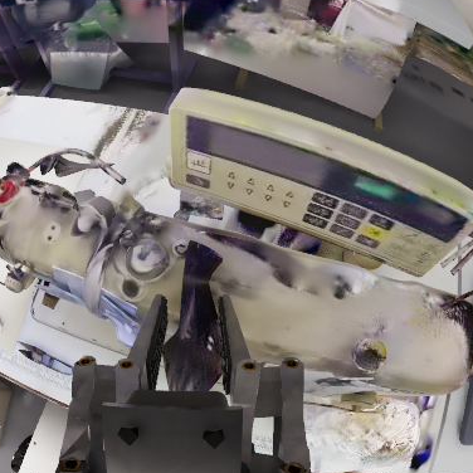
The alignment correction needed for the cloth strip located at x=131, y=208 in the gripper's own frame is 5 centimeters left and 6 centimeters up.
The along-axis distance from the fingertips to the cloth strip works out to 6 centimeters.
